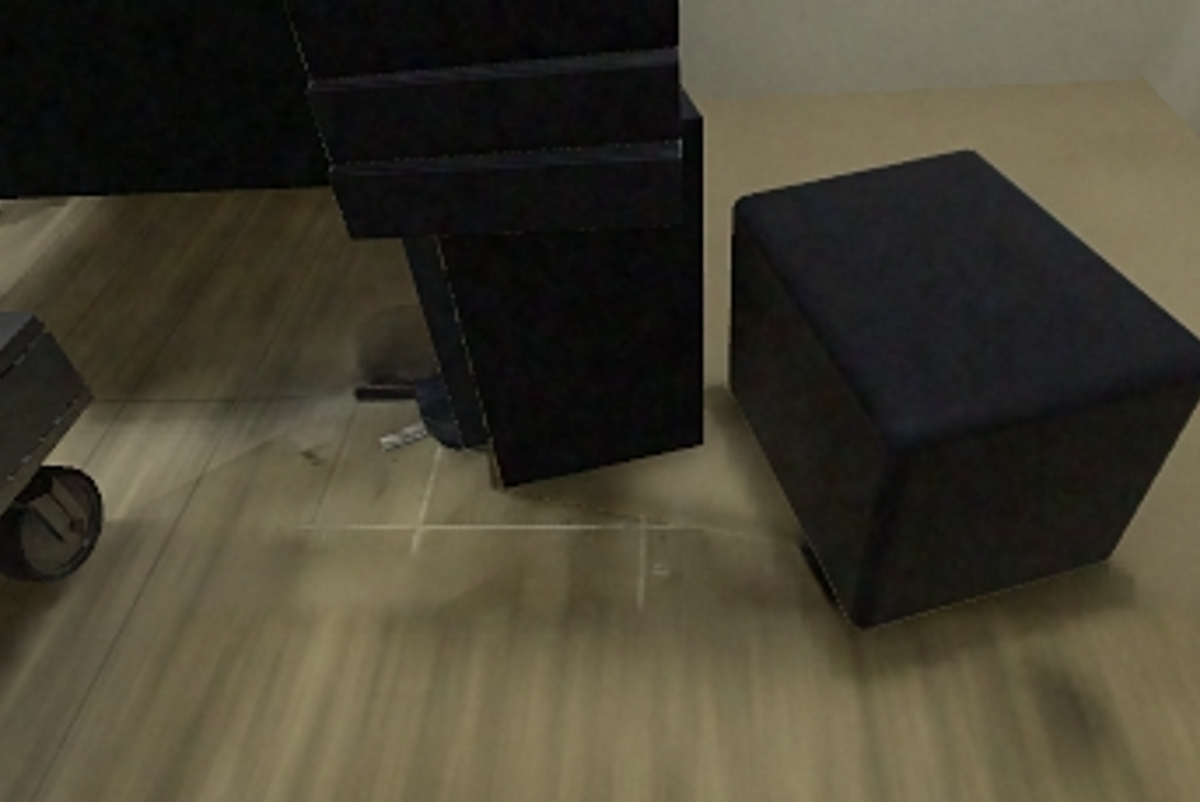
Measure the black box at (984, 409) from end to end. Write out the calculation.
Real span ≈ 53.5 cm
Opposite edges: (913, 160), (1033, 580)
Span in the image = √((1033 − 913)² + (580 − 160)²) = 437 px
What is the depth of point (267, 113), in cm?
175.1
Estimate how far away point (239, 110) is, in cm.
174.9
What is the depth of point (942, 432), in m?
0.772
